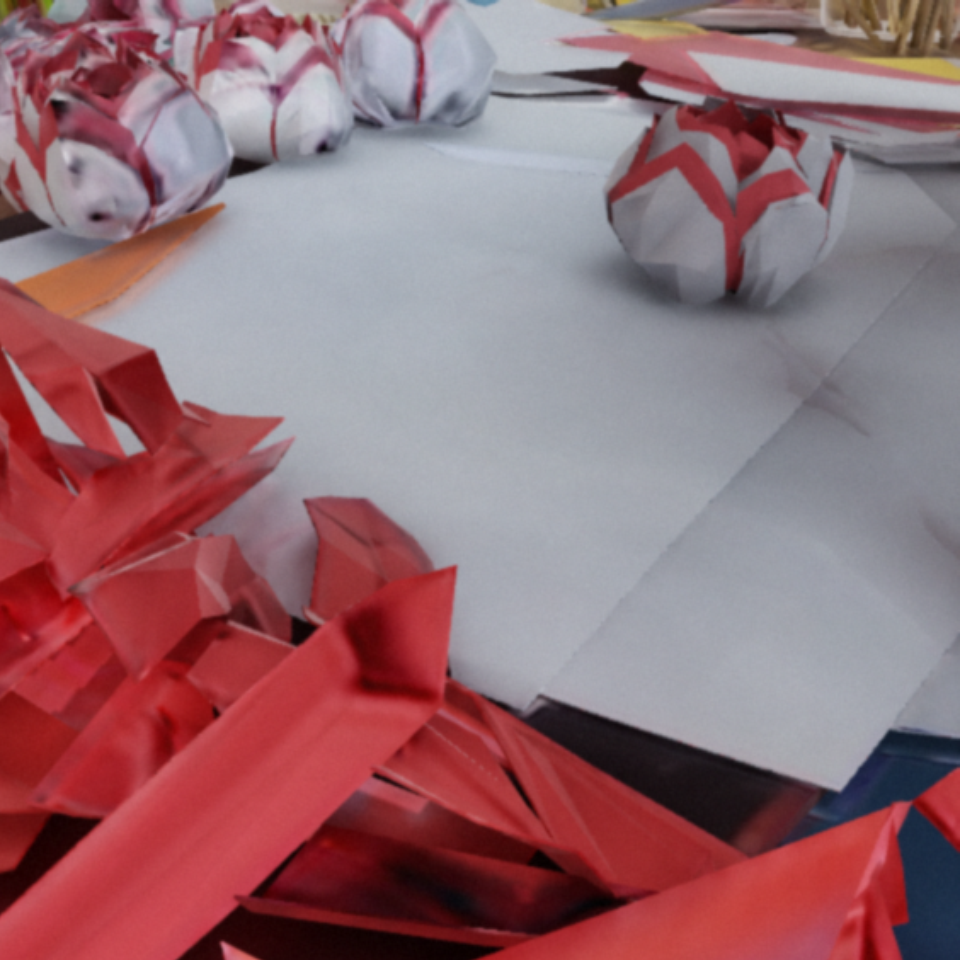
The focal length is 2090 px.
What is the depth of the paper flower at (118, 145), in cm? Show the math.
Actual size: about 5.3 cm
Edge pixels: (19, 182), (214, 110)
Size in pixels = sqrt((214 - 19)^2 + (182 - 110)^2) = 208 px
Depth = focal length * actual size / size in pixels = 2090 * 5.3 / 208 = 53.3 cm
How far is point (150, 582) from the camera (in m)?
0.275
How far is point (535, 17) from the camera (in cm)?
77.4
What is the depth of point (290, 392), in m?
0.441
